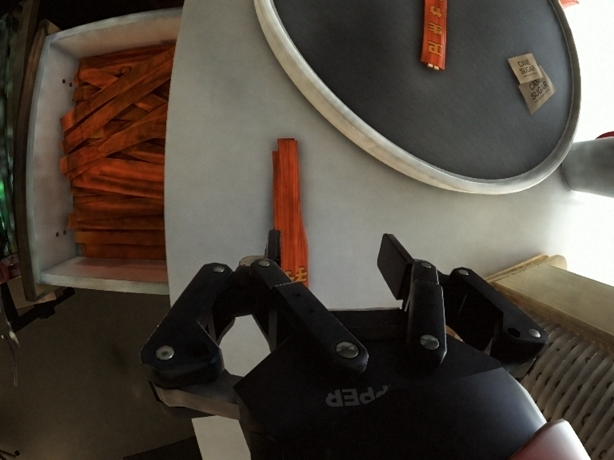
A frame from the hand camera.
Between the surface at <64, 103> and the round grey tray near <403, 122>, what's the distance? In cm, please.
46.9
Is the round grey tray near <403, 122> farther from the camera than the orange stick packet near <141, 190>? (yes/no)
no
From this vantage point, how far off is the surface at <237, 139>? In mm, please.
239
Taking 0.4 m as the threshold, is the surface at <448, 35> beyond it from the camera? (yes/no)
no
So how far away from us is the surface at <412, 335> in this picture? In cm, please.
7.8
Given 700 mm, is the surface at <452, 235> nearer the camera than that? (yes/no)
yes
